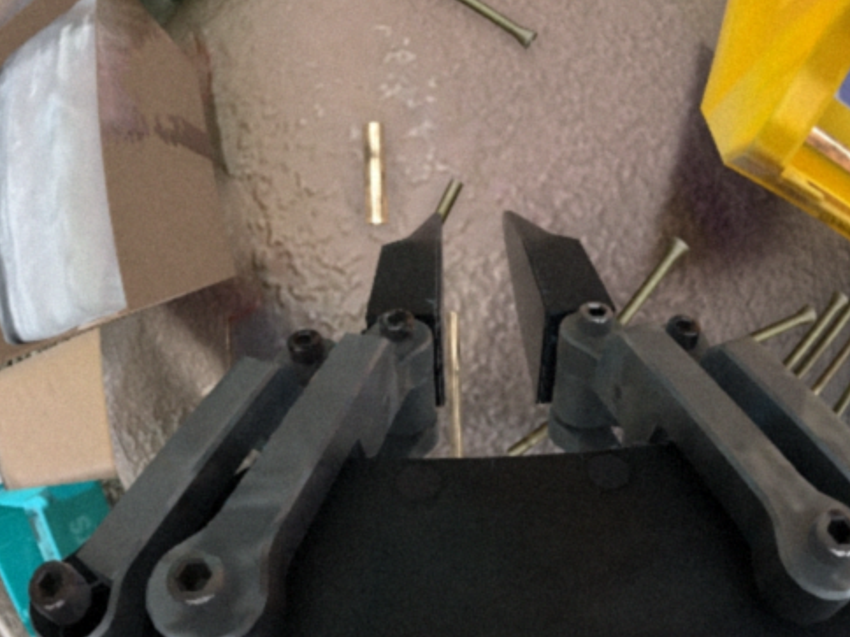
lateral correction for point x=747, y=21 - right
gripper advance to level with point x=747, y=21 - 4 centimetres
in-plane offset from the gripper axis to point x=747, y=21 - right 10 centimetres / up 7 centimetres
